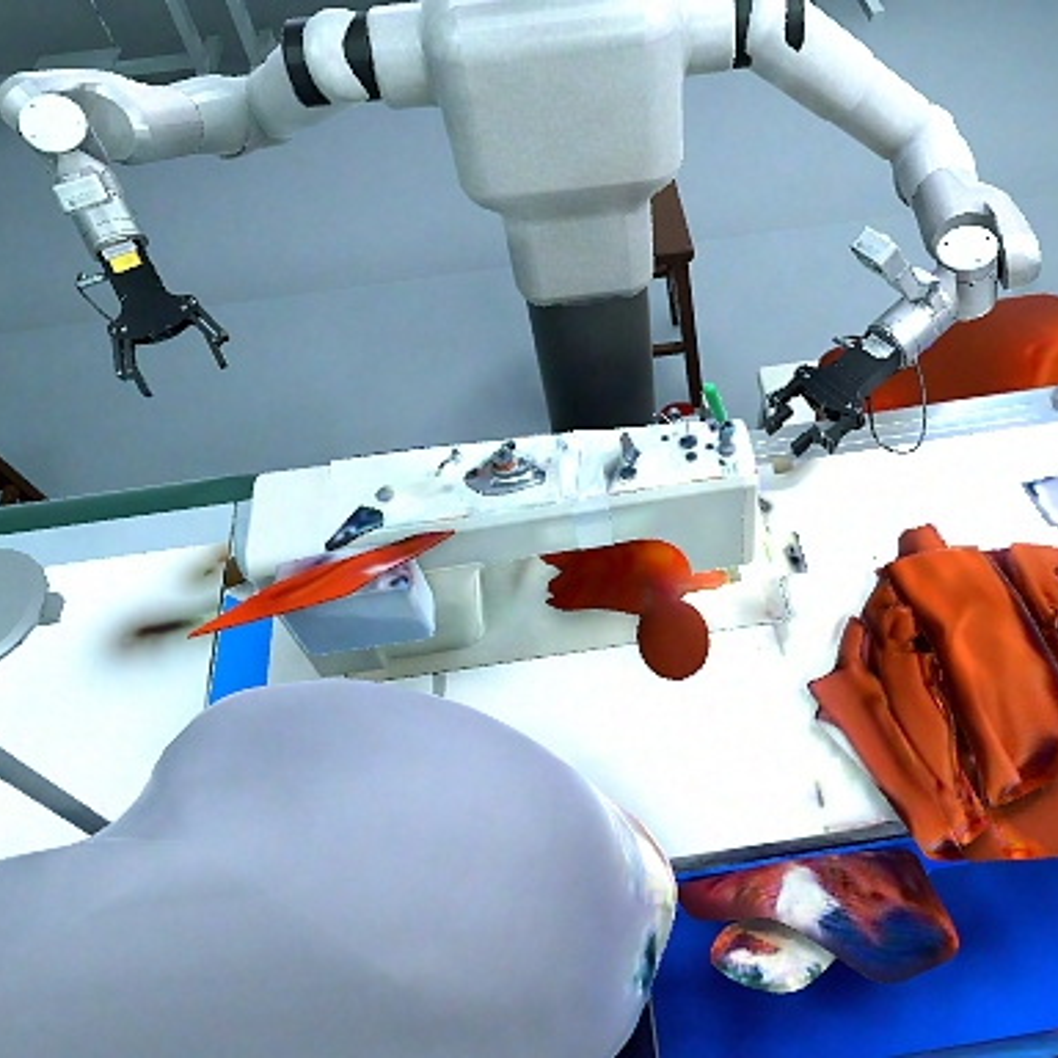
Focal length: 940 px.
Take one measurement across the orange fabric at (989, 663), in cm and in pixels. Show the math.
Physical size ≈ 11.5 cm
Edges: (945, 684), (1044, 639)
Size in pixels = √((1044 − 945)² + (684 − 639)²) = 109 px
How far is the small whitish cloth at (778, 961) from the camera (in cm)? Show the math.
Physical size ≈ 8.8 cm
Edges: (722, 933), (812, 978)
Size in pixels = √((812 − 722)² + (978 − 933)²) = 101 px
Depth = focal length × physical size ÷ size in pixels = 940 × 8.8 ÷ 101 = 81.9 cm
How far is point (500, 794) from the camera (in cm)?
70.0
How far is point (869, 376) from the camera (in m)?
0.952
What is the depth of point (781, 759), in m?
0.971
